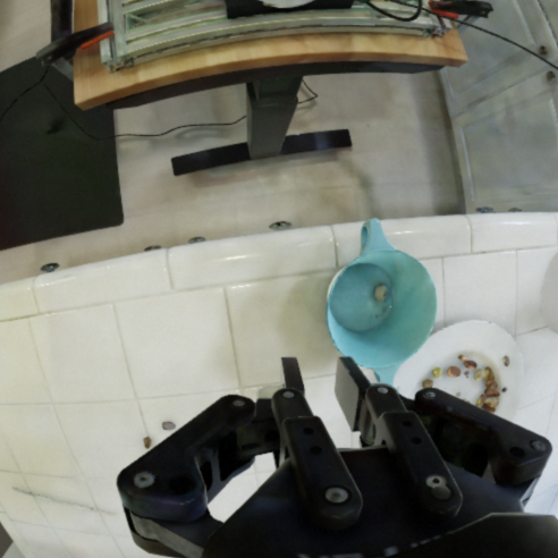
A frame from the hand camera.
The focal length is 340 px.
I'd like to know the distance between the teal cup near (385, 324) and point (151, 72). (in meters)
0.434 m
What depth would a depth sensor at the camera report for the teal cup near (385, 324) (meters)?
0.316 m
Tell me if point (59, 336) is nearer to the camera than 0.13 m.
No
